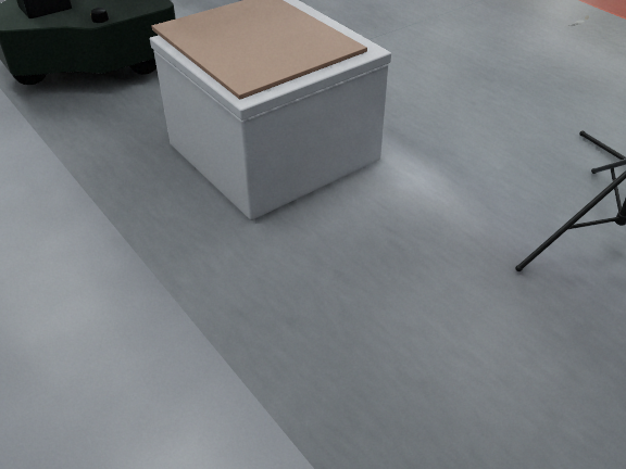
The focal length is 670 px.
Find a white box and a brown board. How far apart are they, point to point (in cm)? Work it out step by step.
White box: at (328, 123), depth ≈ 226.5 cm
Brown board: at (280, 53), depth ≈ 220.8 cm
Difference in the image plane ≈ 27.1 cm
Depth difference = 226.5 − 220.8 = 5.7 cm
Straight-line distance = √(difference in the image plane² + depth difference²) = √(27.1² + 5.7²) = 27.7 cm
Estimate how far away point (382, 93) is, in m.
2.358
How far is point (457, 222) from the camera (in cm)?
231.1
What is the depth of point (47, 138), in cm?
263.2
